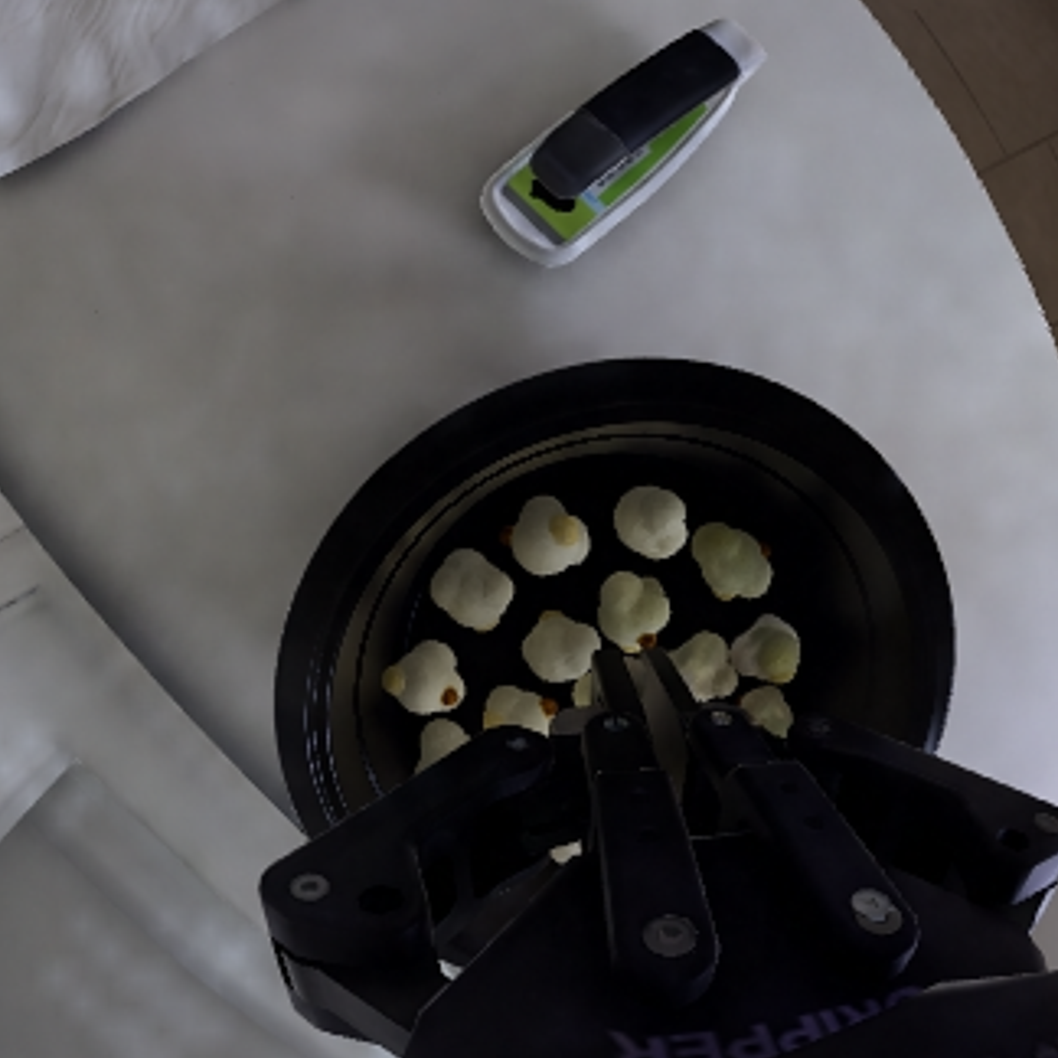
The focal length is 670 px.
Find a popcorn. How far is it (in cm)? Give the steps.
Location: (638, 605)
Opposite edges: (598, 612), (669, 612)
Size in the image = 669 - 598 = 71 px
Physical size ≈ 2.0 cm
Depth = focal length × physical size / size in the image = 670 × 2.0 / 71 = 18.9 cm
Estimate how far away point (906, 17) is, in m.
0.699
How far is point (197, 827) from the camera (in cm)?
21.3
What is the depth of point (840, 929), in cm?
6.5
